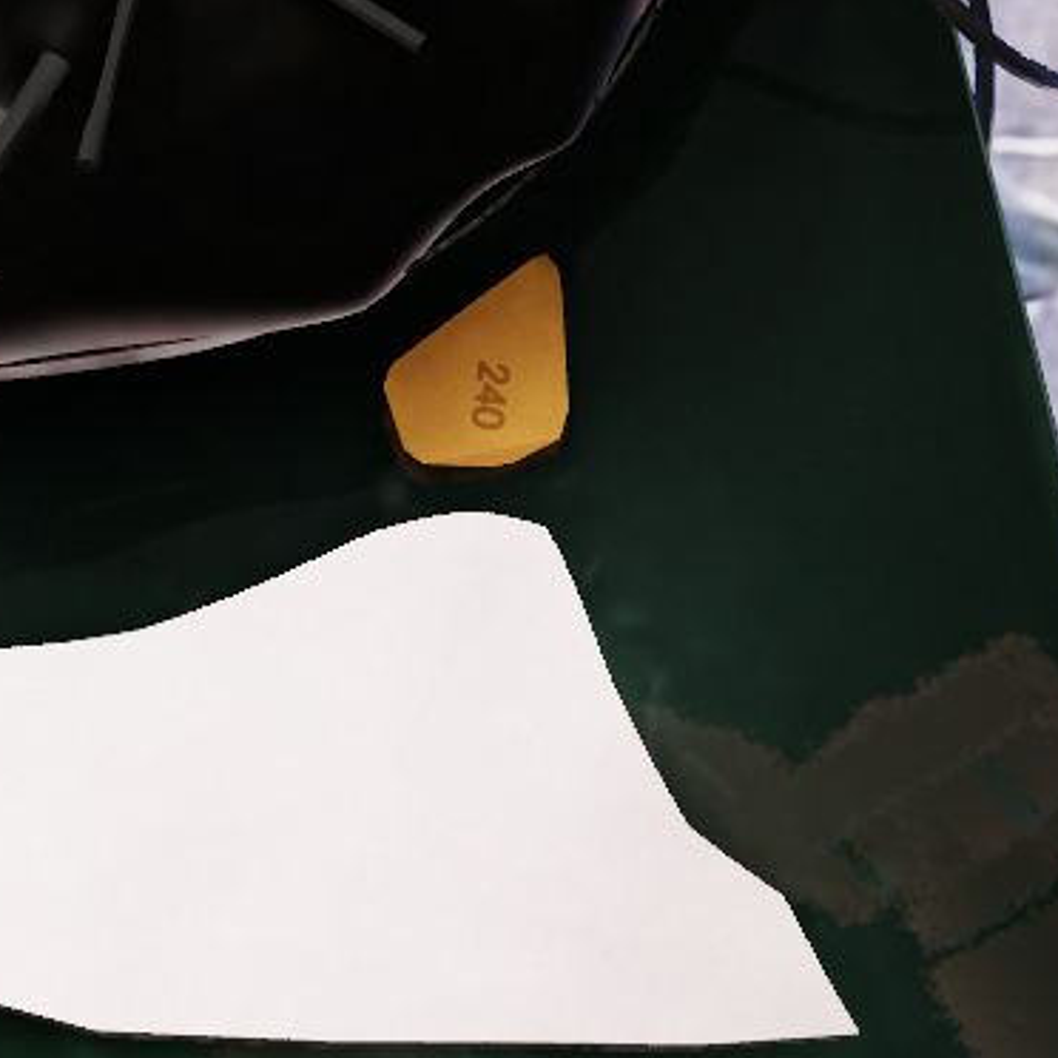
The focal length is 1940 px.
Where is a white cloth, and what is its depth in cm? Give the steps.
Location: (408, 729)
Edges: (383, 529), (383, 1040)
Size in the image = 1040 - 529 = 511 px
Physical size ≈ 9.4 cm
Depth = focal length × physical size / size in the image = 1940 × 9.4 / 511 = 35.7 cm
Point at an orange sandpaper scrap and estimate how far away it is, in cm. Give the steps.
Location: (490, 382)
Edges: (452, 318), (545, 446)
Size in the image = √((545 - 452)² + (446 - 318)²) = 158 px
Physical size ≈ 3.3 cm
Depth = focal length × physical size / size in the image = 1940 × 3.3 / 158 = 40.5 cm
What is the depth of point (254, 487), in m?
0.385
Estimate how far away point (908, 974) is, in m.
0.363
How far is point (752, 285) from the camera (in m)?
0.408
